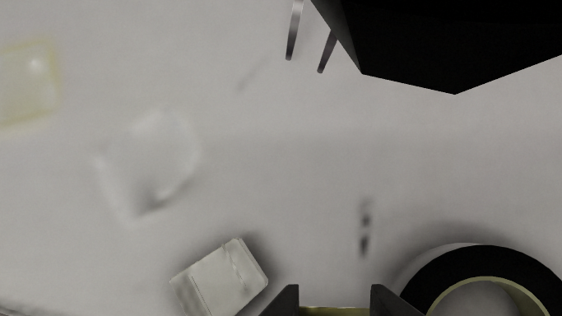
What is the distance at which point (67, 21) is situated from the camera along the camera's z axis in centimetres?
18.3

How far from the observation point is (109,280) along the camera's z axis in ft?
0.556

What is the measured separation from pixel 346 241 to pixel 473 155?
0.171 feet

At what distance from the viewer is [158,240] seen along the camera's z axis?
0.171 m

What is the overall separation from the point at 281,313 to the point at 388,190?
81mm

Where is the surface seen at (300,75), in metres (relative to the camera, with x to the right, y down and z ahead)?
(0.007, -0.029, 0.176)

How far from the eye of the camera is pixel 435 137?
171mm

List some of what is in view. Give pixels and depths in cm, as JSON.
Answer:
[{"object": "small white connector", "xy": [206, 311], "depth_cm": 15.8}]

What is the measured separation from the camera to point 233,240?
0.526 feet

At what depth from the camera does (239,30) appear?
179 mm

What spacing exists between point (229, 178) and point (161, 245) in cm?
3.1

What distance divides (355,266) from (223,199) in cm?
4.9

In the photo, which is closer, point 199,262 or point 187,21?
point 199,262

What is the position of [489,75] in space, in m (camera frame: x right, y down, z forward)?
(0.008, -0.003, 0.019)

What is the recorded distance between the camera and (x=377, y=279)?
16.5 cm

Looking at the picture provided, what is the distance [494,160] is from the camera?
0.168 m
